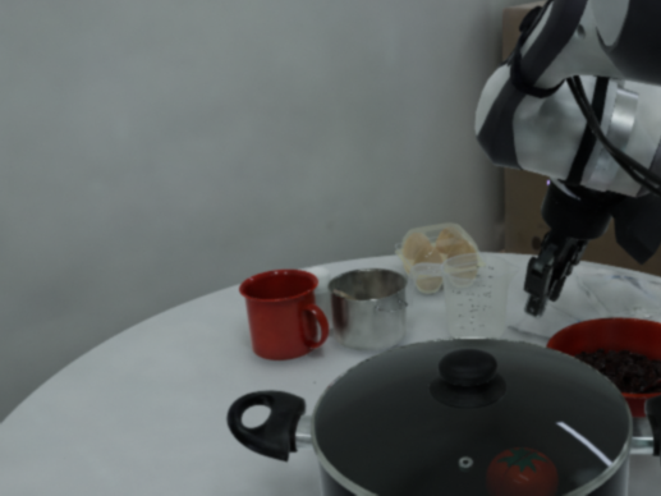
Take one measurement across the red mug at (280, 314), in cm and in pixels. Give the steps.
Actual size ≈ 8.6 cm
Edges: (248, 322), (318, 306)
Size in the image = √((318 - 248)² + (322 - 306)²) = 72 px
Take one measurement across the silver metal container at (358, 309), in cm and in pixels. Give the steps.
Actual size ≈ 8.8 cm
Edges: (331, 309), (406, 309)
Size in the image = 406 - 331 = 75 px
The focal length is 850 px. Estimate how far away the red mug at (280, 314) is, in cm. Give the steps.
Distance = focal length · actual size / size in the image = 850 · 8.6 / 72 = 101.5 cm
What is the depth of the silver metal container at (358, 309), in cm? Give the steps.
Distance = focal length · actual size / size in the image = 850 · 8.8 / 75 = 99.7 cm
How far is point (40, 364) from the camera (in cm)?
120.9
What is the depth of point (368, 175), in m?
1.543
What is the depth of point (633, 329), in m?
0.913
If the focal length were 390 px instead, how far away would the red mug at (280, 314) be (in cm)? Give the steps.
Distance = focal length · actual size / size in the image = 390 · 8.6 / 72 = 46.6 cm
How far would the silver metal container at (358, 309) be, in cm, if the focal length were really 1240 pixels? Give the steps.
Distance = focal length · actual size / size in the image = 1240 · 8.8 / 75 = 145.5 cm
